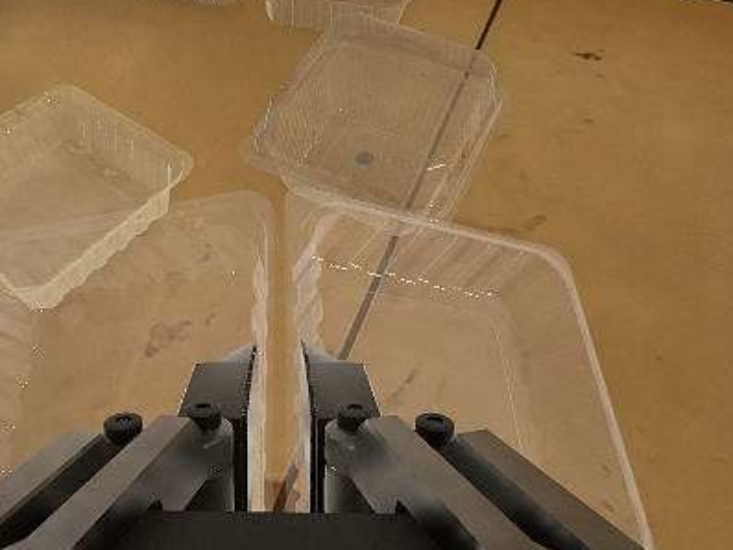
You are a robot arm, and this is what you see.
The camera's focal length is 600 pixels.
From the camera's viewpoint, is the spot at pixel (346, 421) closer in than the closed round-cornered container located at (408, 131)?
Yes

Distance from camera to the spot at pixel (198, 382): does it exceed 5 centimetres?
Yes

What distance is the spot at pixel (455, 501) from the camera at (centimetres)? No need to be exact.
Approx. 8 centimetres

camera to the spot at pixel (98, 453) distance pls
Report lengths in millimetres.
Approx. 83 millimetres

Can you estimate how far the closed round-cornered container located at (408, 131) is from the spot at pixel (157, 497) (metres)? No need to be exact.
Approx. 0.20 metres

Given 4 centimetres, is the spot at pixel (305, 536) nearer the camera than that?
No

